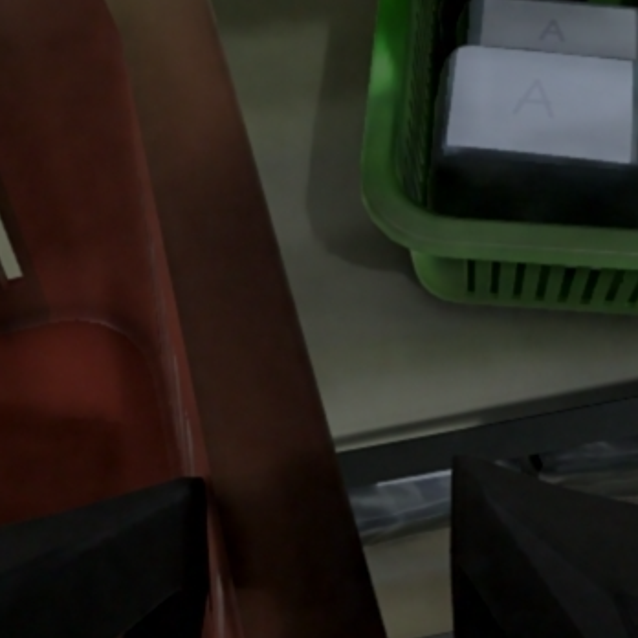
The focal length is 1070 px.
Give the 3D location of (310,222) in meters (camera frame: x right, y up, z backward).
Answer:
(-0.004, 0.046, -0.507)

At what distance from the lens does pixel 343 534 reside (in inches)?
4.30

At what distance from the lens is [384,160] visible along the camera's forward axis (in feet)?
1.347

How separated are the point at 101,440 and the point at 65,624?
13.8cm

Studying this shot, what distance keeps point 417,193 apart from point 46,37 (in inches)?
12.75

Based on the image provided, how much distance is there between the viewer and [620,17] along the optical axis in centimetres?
46.3

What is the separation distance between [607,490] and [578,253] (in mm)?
481

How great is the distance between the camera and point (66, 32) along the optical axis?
0.165 meters

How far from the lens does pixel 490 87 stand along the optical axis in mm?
424

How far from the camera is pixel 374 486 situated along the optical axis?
0.820 m

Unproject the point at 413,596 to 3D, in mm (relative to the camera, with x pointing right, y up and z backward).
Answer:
(73, -210, -839)

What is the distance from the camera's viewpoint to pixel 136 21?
5.66 inches

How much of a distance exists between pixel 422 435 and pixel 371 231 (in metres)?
0.103

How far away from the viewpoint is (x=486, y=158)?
0.415 metres

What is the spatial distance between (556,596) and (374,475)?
429 mm

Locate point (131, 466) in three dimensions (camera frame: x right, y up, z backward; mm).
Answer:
(-36, -28, -212)

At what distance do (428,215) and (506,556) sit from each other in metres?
0.326

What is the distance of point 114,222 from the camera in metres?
0.199
